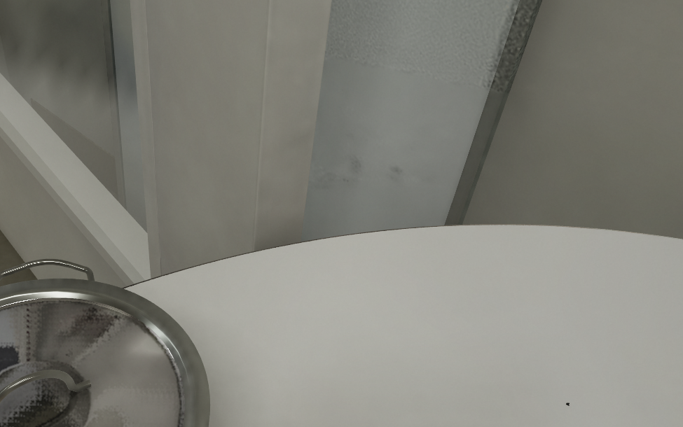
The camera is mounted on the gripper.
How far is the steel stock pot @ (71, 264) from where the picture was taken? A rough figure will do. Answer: 0.26 m
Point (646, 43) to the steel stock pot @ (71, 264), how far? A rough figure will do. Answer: 0.54 m
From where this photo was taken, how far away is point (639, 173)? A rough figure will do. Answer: 0.70 m
